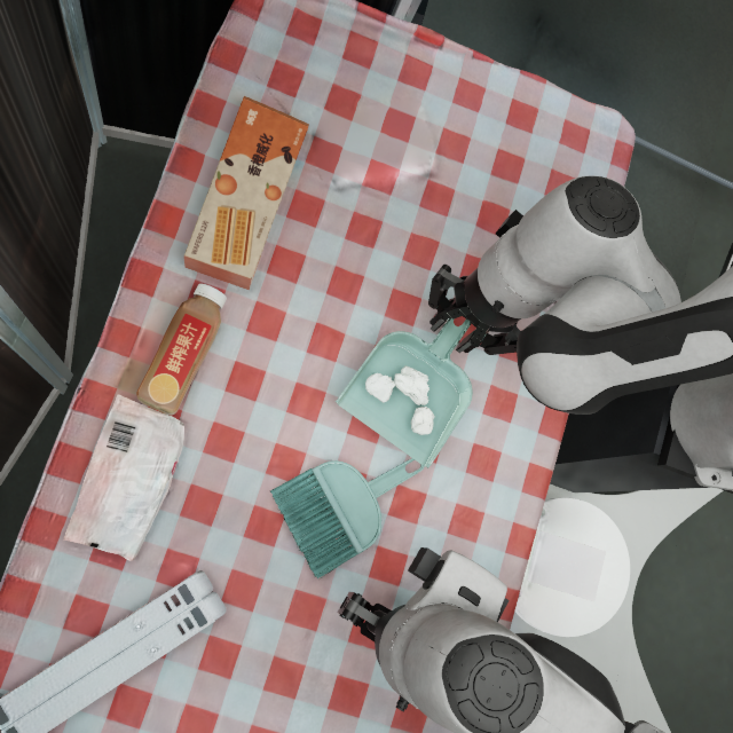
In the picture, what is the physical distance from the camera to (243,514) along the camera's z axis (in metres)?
1.053

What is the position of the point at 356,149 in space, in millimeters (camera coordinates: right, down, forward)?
(-13, -291, 1159)

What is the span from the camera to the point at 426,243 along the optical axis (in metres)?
1.152

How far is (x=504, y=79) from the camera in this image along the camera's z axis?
122.0 cm

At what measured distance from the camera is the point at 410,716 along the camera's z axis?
1.055m

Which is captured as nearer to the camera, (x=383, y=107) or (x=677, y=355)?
(x=677, y=355)

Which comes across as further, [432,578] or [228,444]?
[228,444]

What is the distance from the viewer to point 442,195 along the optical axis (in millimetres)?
1173

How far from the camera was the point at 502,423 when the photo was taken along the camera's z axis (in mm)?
1138

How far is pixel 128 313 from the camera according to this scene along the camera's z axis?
1.059 m

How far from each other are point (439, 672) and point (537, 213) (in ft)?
1.395

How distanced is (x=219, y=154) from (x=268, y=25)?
0.192m

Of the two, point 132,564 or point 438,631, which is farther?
point 132,564

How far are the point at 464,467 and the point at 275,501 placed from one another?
24.7cm

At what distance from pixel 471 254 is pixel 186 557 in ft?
1.763

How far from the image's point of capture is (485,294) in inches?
35.92

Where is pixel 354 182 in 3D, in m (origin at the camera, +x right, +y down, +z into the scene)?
(-0.016, -0.244, 1.150)
